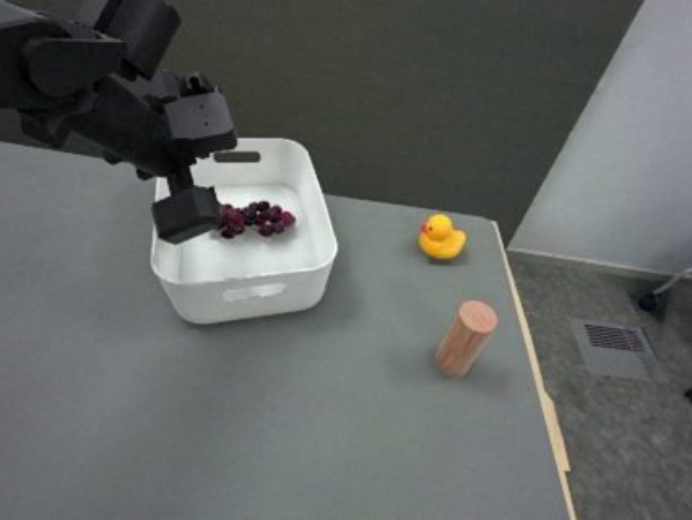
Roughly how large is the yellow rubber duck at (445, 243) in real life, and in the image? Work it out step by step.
Real size ≈ 7.3 cm
Opposite edges: (424, 224), (458, 254)
Apparent size = √((458 − 424)² + (254 − 224)²) = 45 px
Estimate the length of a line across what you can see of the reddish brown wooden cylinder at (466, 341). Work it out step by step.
Real size ≈ 4.1 cm
Opposite edges: (448, 331), (480, 348)
Apparent size = √((480 − 448)² + (348 − 331)²) = 36 px
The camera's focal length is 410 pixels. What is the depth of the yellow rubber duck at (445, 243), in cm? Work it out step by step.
Distance from the camera = focal length × real size / apparent size = 410 × 7.3 / 45 = 66.5 cm
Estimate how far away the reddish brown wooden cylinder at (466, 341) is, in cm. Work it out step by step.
Distance from the camera = focal length × real size / apparent size = 410 × 4.1 / 36 = 46.7 cm
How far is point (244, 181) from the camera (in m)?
0.689
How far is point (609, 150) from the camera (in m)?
1.508
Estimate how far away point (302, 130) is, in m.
1.379
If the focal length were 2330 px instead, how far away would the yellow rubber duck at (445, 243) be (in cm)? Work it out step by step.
Distance from the camera = focal length × real size / apparent size = 2330 × 7.3 / 45 = 378.0 cm
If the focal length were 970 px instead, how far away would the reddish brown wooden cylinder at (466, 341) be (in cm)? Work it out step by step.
Distance from the camera = focal length × real size / apparent size = 970 × 4.1 / 36 = 110.5 cm
